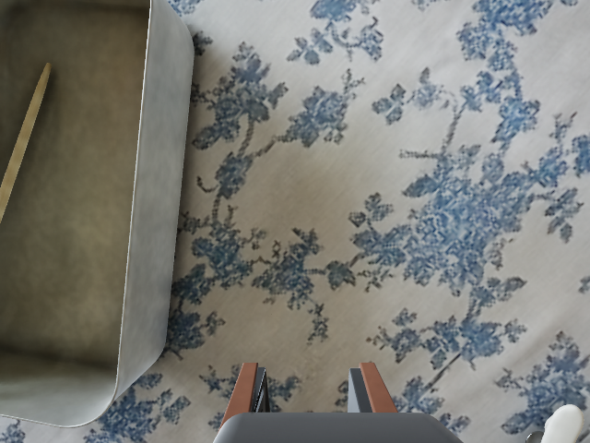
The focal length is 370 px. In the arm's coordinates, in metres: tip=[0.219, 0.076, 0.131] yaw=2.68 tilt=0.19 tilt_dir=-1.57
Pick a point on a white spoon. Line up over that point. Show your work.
White spoon: at (571, 425)
Going straight down, the gripper lands at: (317, 302)
Gap right in the picture ≈ 0.126 m
Gap up in the picture ≈ -0.052 m
Picture right, in the arm's axes = (cos(yaw), sin(yaw)) = (cos(2.68), sin(2.68)) = (-0.895, 0.445)
Picture up, in the arm's axes = (-sin(yaw), cos(yaw)) = (-0.445, -0.895)
Move = gap right × picture right + gap up × picture up = 0.126 × (-0.895, 0.445) + (-0.052) × (-0.445, -0.895) = (-0.090, 0.103) m
Target = tip + move = (0.219, 0.076) + (-0.090, 0.103) = (0.129, 0.179) m
Distance to move = √((-0.090)² + 0.103²) = 0.137 m
Lined up already (within 0.02 m)? 0.137 ≥ 0.02, so no
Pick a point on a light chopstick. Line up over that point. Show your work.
Light chopstick: at (31, 112)
Going straight down, the gripper lands at: (317, 302)
Gap right in the picture ≈ -0.161 m
Gap up in the picture ≈ 0.108 m
Picture right, in the arm's axes = (cos(yaw), sin(yaw)) = (cos(2.68), sin(2.68)) = (-0.895, 0.445)
Picture up, in the arm's axes = (-sin(yaw), cos(yaw)) = (-0.445, -0.895)
Move = gap right × picture right + gap up × picture up = -0.161 × (-0.895, 0.445) + 0.108 × (-0.445, -0.895) = (0.096, -0.168) m
Target = tip + move = (0.219, 0.076) + (0.096, -0.168) = (0.315, -0.092) m
Distance to move = √(0.096² + (-0.168)²) = 0.193 m
Lined up already (within 0.02 m)? 0.193 ≥ 0.02, so no
